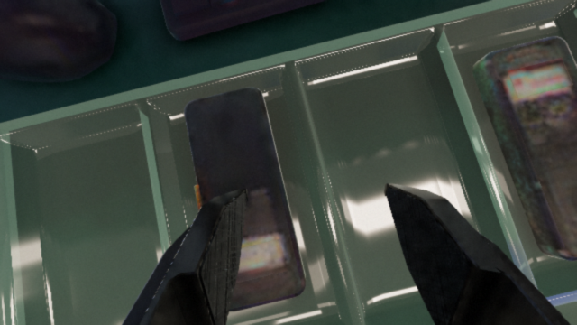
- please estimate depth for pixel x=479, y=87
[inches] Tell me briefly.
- From the lens, pixel x=479, y=87 is about 5.9 in away.
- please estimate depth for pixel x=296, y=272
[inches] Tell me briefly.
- From the lens, pixel x=296, y=272 is about 5.0 in away.
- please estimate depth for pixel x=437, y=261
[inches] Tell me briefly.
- From the lens, pixel x=437, y=261 is about 2.6 in away.
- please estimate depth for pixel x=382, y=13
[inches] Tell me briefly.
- From the lens, pixel x=382, y=13 is about 6.5 in away.
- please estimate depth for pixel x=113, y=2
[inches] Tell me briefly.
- From the lens, pixel x=113, y=2 is about 6.8 in away.
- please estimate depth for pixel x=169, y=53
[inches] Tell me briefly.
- From the lens, pixel x=169, y=53 is about 6.6 in away.
